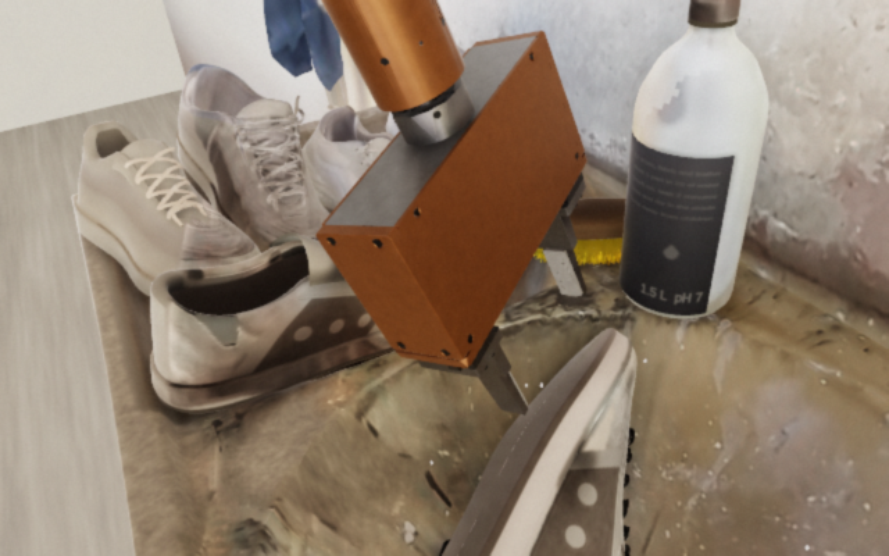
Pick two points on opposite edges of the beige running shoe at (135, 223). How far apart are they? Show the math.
Physical span ~ 11.4 cm
Opposite edges: (104, 250), (187, 179)
Span in the image = sqrt((187 - 104)**2 + (250 - 179)**2) = 109 px
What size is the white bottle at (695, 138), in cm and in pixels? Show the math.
Physical span ~ 22.4 cm
Opposite edges: (660, 315), (719, 22)
Span in the image = sqrt((719 - 660)**2 + (315 - 22)**2) = 299 px
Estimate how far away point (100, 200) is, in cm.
66.9
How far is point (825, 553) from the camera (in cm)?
49.1
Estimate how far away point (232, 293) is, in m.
0.577
